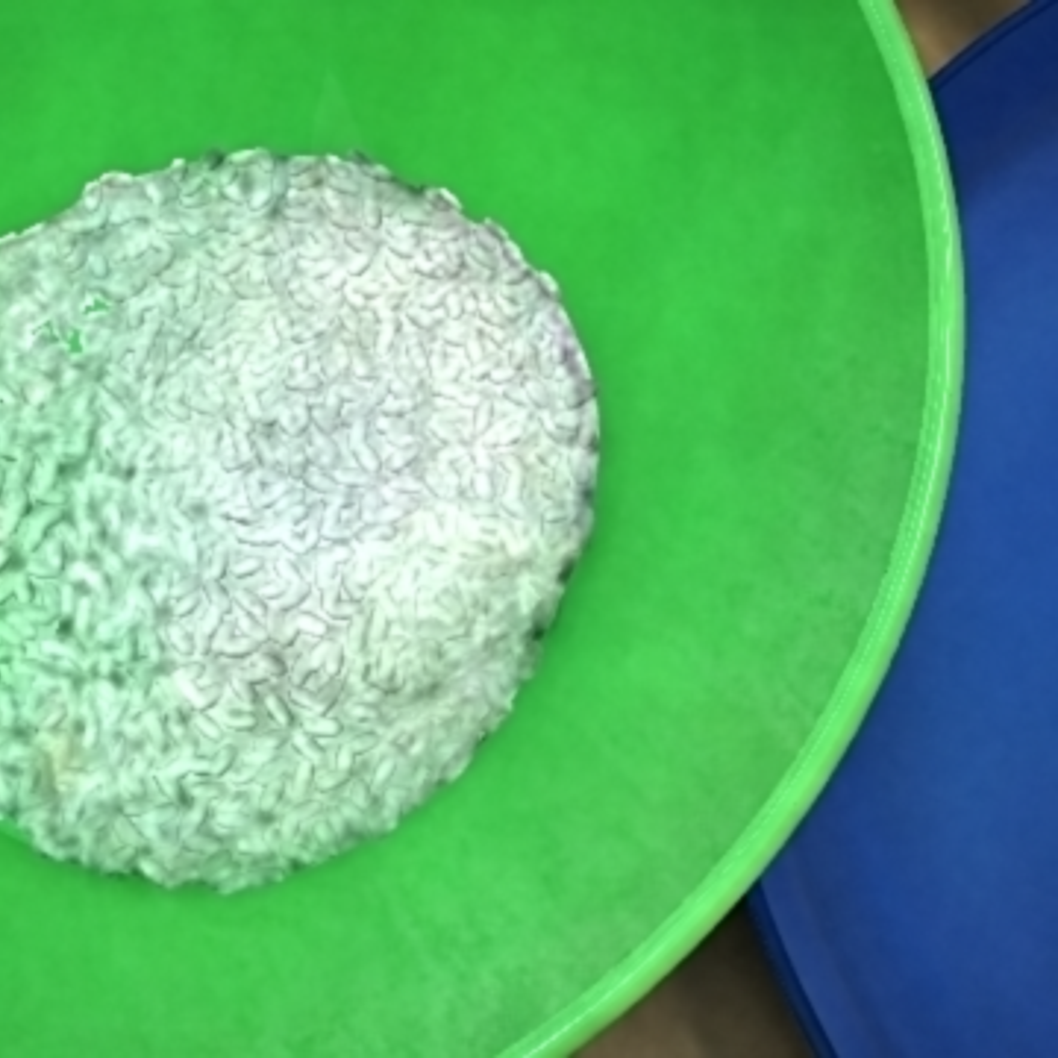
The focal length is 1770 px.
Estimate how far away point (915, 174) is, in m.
0.15
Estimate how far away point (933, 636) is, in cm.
20.3
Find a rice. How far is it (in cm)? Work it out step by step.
Location: (348, 436)
Edges: (226, 457), (416, 437)
Size in pixels = √((416 − 226)² + (457 − 437)²) = 191 px
True size ≈ 2.3 cm
Distance from the camera = focal length × true size ÷ size in pixels = 1770 × 2.3 ÷ 191 = 21.3 cm
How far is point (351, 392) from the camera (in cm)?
21.1
